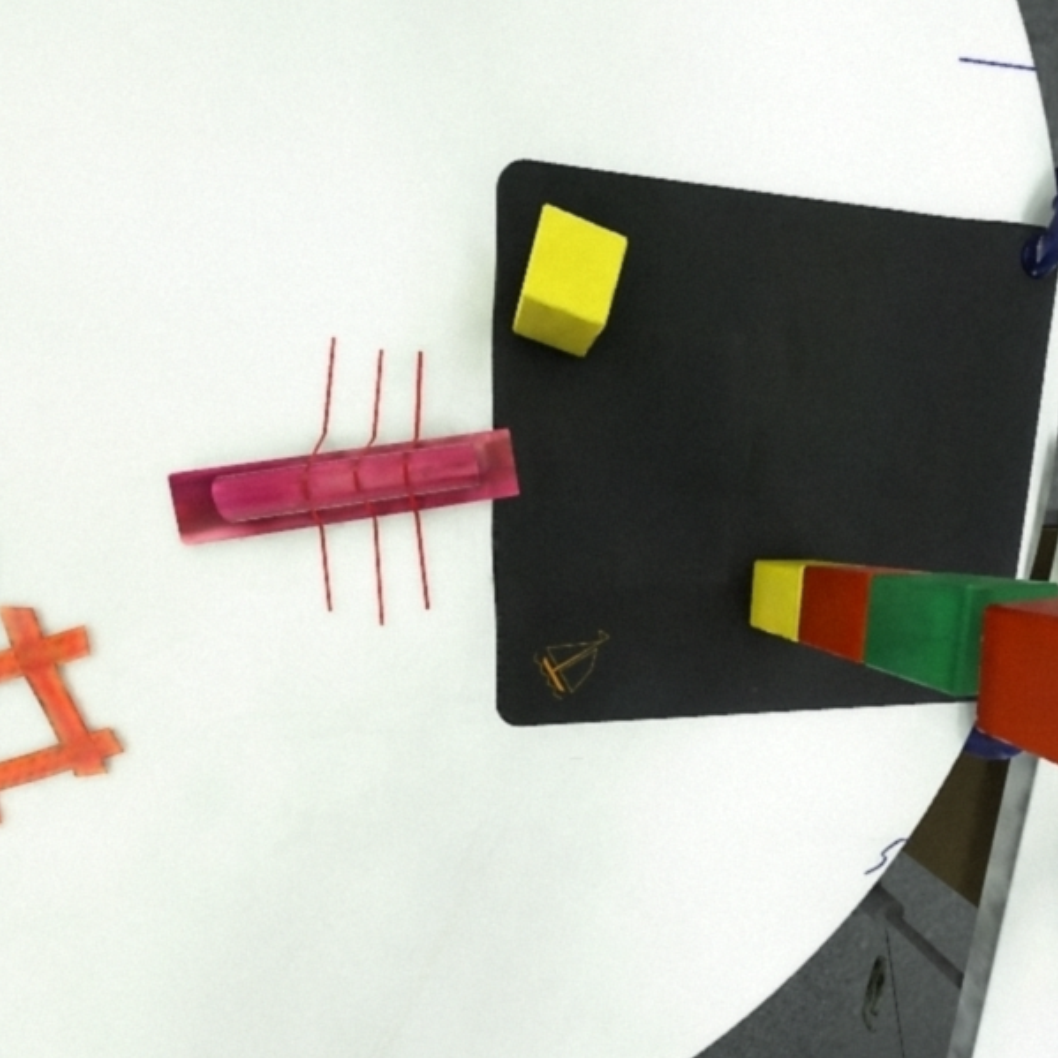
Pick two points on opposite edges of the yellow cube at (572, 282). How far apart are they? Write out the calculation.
True span: about 4.9 cm
Opposite edges: (526, 270), (612, 293)
Apparent span = sqrt((612 - 526)^2 + (293 - 270)^2) = 89 px
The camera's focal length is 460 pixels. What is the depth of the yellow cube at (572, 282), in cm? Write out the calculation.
Depth = focal length * true span / apparent span = 460 * 4.9 / 89 = 25.3 cm
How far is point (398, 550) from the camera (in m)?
0.304
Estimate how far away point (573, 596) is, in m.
0.324
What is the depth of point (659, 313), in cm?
31.0
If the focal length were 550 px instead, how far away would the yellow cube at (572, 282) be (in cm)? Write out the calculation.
Depth = focal length * true span / apparent span = 550 * 4.9 / 89 = 30.3 cm
